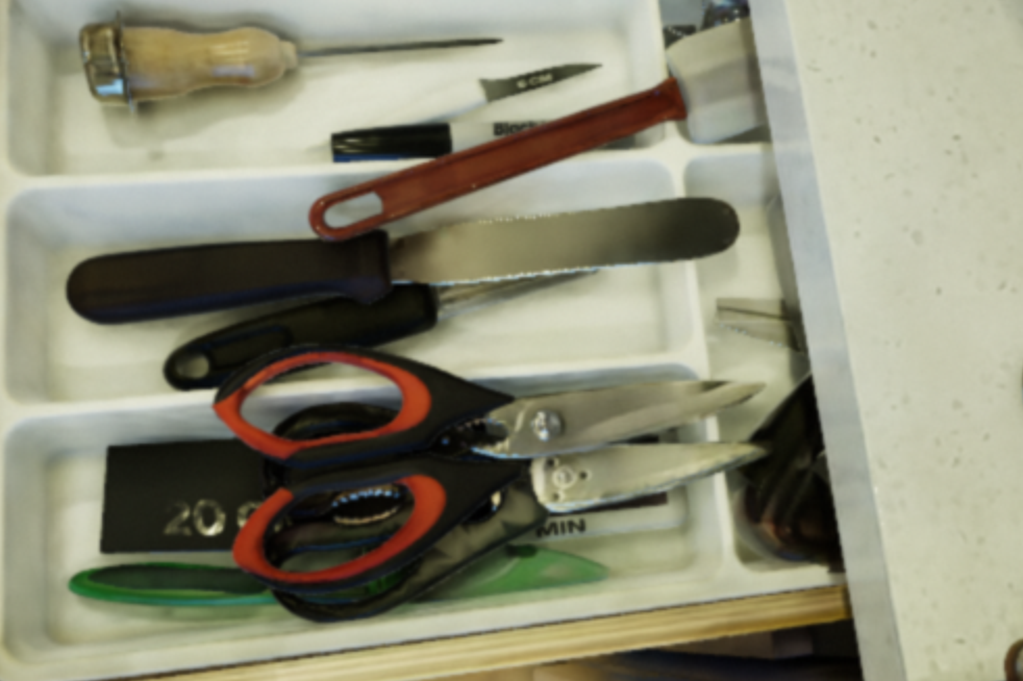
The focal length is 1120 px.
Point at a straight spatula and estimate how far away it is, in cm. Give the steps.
Position in the image: (373, 269)
Edge pixels: (66, 294), (739, 229)
Apparent size = √((739 − 66)² + (294 − 229)²) = 676 px
Actual size ≈ 27.9 cm
Depth = focal length × actual size ÷ apparent size = 1120 × 27.9 ÷ 676 = 46.2 cm
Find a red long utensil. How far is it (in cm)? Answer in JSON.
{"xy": [724, 94], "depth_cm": 49.7}
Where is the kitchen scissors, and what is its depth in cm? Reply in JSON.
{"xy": [605, 411], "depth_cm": 45.1}
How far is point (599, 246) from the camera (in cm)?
47.6
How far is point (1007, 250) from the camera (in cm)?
38.0
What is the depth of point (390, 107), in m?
0.521
